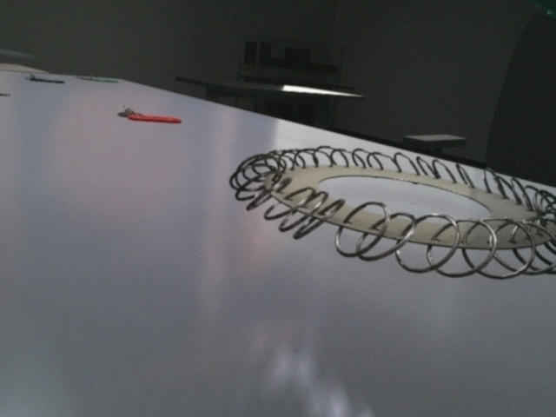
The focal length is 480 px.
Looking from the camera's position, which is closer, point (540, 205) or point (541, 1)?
point (541, 1)

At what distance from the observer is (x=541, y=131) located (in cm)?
142.0

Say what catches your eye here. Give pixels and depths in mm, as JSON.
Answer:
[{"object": "disc", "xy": [503, 234], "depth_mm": 195}, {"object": "key", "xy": [133, 116], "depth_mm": 453}]

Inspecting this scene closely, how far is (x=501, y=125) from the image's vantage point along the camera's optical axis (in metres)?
1.499

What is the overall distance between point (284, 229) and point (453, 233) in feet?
0.221

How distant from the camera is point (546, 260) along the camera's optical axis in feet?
0.616

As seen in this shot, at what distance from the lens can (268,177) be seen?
24.8 centimetres

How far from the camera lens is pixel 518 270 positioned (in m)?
0.167

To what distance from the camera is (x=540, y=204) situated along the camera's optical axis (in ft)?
0.725

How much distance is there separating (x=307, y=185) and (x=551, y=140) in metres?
1.418

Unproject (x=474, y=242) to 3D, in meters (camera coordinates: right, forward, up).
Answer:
(0.075, 0.181, -0.013)

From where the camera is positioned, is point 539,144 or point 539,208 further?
point 539,144

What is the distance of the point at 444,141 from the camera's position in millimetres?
1384

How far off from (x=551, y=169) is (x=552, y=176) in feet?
0.068

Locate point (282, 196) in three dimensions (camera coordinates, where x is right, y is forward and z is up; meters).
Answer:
(0.002, 0.215, 0.005)

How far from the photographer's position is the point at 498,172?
4.931 ft

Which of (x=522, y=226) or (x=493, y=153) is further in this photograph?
(x=493, y=153)

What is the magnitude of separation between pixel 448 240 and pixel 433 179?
0.119 m
